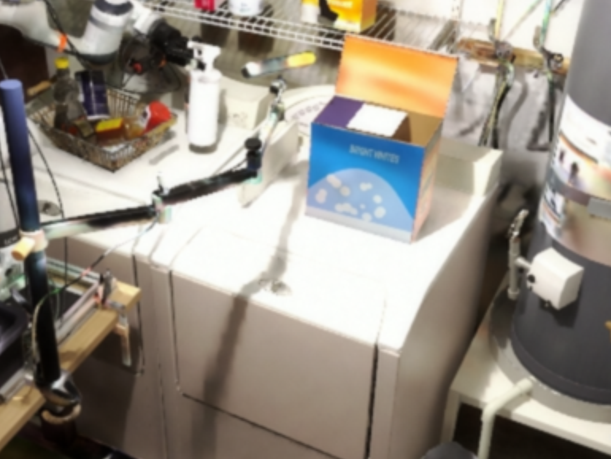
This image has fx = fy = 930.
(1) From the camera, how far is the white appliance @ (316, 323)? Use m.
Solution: About 2.16 meters from the camera.
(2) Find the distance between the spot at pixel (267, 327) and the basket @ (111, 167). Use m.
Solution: About 0.62 meters.
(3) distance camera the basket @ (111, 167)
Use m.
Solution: I'd say 2.47 meters.
